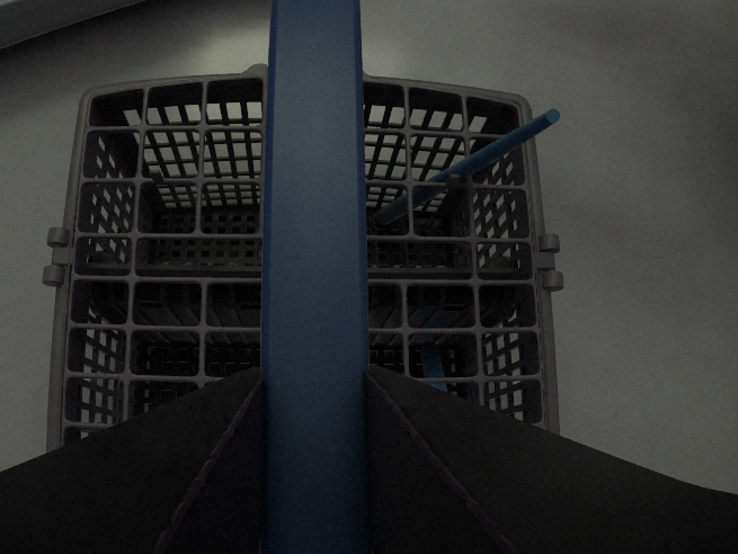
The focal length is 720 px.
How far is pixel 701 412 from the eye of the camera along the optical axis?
1.103 feet

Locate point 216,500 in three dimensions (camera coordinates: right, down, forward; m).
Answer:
(-0.014, 0.021, 0.063)

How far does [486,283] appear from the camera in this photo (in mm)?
212

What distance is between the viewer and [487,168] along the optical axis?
269 millimetres

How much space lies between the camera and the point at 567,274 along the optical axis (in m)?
0.347

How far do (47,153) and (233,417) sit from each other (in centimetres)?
30.3

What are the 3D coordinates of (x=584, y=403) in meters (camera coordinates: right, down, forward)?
(0.102, 0.061, 0.331)

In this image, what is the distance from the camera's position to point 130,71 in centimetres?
34.8

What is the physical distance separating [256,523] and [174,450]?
1.32 inches

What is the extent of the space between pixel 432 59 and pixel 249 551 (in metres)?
0.323

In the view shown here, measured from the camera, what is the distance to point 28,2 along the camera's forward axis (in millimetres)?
297

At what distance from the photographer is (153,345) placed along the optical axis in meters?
0.294

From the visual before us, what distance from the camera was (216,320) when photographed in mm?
256

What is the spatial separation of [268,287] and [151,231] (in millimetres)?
228
